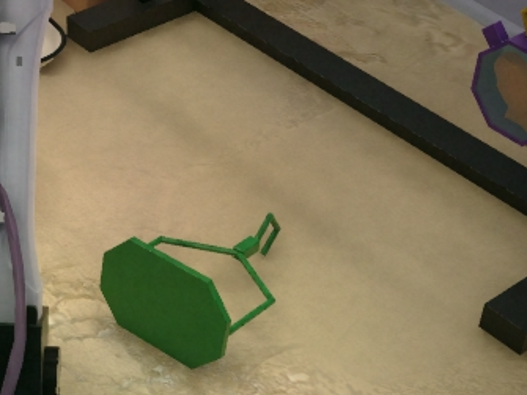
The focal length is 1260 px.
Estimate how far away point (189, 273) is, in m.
0.899
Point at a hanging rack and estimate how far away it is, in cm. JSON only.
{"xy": [305, 54], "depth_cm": 125.0}
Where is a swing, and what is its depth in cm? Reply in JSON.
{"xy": [167, 309], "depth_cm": 92.7}
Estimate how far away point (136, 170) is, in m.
1.123
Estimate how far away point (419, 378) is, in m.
0.934
